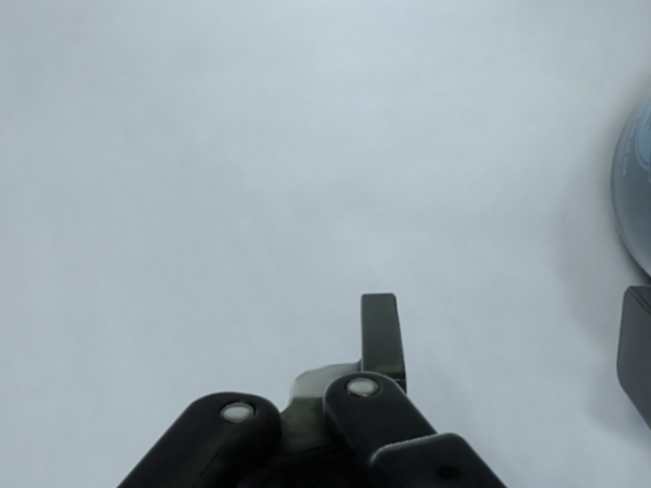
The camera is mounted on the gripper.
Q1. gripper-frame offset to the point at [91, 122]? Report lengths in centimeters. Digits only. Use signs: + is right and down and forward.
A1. (-12.5, -1.9, 13.9)

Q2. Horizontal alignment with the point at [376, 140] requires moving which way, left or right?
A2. left

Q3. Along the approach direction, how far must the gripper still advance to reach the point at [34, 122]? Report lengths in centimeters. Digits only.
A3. 13.9

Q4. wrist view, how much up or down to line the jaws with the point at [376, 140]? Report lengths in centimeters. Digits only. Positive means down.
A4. -1.2

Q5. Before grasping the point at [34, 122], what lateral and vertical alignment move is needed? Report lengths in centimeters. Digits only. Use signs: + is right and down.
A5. (-14.6, -1.9)

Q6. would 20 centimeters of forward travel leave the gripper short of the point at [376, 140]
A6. No

